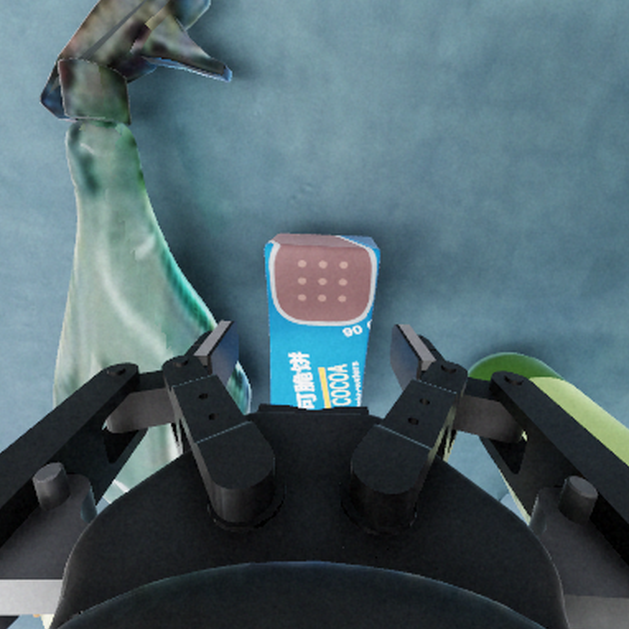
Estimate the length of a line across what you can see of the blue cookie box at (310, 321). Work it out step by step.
Physical size ≈ 5.2 cm
Edge pixels: (270, 321), (370, 321)
Size in pixels = 370 - 270 = 100 px
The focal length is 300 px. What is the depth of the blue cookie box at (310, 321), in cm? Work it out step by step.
Depth = focal length × physical size / size in pixels = 300 × 5.2 / 100 = 15.6 cm
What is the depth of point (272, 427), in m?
0.077
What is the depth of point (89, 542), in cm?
5.1
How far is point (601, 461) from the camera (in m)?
0.067
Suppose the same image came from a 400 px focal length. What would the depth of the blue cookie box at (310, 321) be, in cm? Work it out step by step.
Depth = focal length × physical size / size in pixels = 400 × 5.2 / 100 = 20.8 cm
